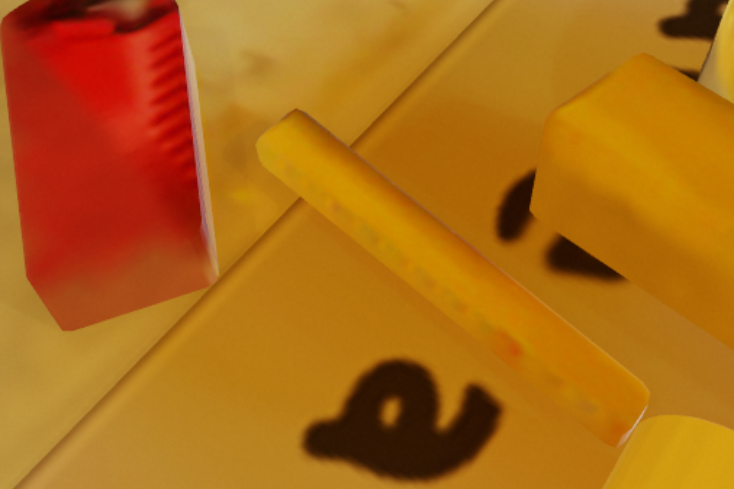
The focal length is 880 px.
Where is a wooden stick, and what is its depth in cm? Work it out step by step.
Position in the image: (549, 347)
Endpoints: (431, 303), (475, 248)
Apparent size = sqrt((475 - 431)^2 + (303 - 248)^2) = 70 px
True size: about 1.4 cm
Distance = focal length * true size / apparent size = 880 * 1.4 / 70 = 17.6 cm
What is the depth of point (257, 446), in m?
0.17
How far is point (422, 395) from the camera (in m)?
0.17
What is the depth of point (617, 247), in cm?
17.4
